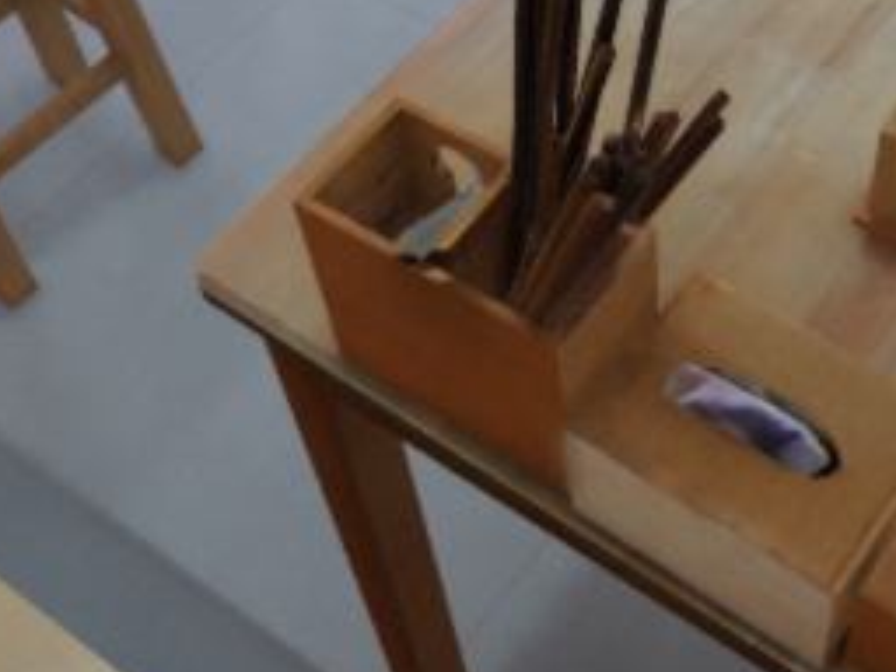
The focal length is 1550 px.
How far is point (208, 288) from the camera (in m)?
0.940
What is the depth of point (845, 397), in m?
0.770
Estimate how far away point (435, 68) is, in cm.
103.8
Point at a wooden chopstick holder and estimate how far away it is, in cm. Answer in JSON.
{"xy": [530, 386], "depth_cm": 77.2}
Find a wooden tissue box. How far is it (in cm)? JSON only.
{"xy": [684, 495], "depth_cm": 74.3}
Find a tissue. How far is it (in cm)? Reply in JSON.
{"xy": [705, 386], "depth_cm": 77.1}
